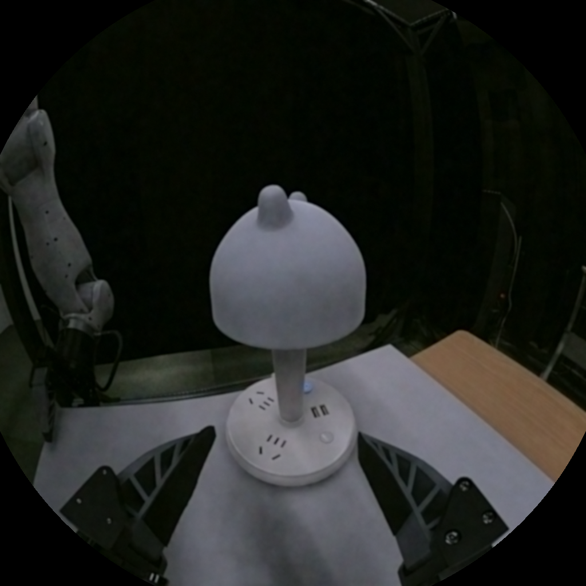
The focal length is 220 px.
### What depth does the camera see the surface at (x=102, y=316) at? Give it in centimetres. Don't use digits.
Twenty-eight centimetres

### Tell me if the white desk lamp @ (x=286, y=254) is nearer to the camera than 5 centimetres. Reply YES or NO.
NO

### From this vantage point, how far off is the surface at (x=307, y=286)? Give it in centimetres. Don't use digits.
Eight centimetres

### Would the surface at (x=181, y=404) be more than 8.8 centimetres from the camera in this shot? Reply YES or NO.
YES

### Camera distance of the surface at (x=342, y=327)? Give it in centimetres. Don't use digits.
Ten centimetres

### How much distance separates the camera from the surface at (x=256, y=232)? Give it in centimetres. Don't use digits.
Nine centimetres

